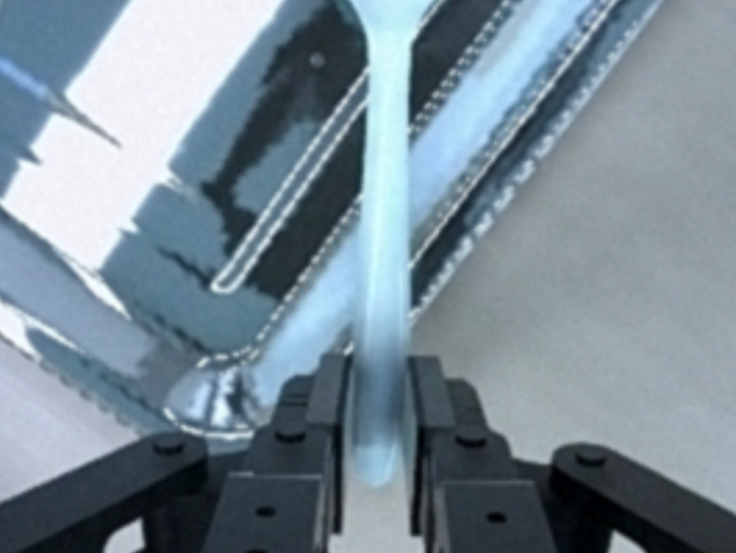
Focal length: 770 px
1. What depth would a depth sensor at the camera report for the spot at pixel x=540, y=521?
3.4 in
2. Relative to the camera, is the spot at pixel x=345, y=307 nearer than the spot at pixel x=184, y=523? (yes/no)
no
3. I'd like the distance from the camera to the spot at pixel x=173, y=165.
7.1 in
4. What distance separates the spot at pixel x=465, y=243 from the camera?
6.6 in
5. The spot at pixel x=165, y=284 is less than 10 in from camera, true? (yes/no)
yes
